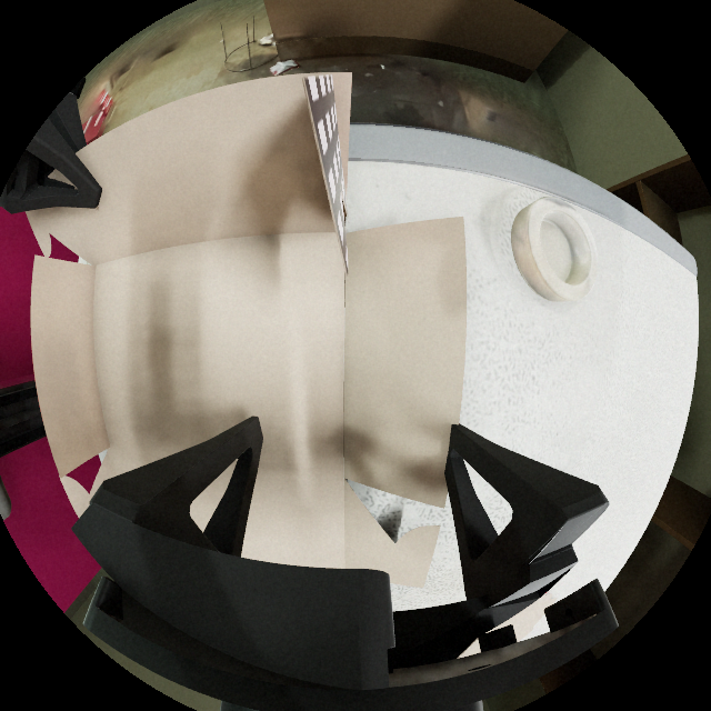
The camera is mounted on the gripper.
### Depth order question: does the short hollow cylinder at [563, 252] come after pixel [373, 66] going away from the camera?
no

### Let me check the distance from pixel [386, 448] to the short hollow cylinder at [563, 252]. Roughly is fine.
16 cm

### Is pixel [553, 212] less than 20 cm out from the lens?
yes

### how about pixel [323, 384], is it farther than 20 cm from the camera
no

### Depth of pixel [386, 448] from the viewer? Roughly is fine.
12 cm

